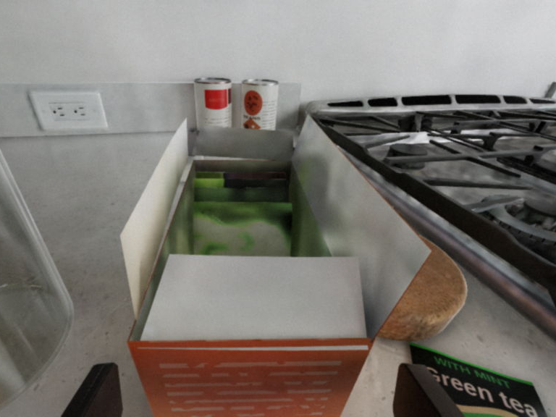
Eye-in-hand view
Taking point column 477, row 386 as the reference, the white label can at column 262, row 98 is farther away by 0.34m.
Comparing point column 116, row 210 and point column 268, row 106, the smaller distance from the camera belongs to point column 116, row 210.
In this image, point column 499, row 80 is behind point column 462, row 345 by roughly 0.61m.
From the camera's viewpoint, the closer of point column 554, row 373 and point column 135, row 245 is point column 135, row 245.
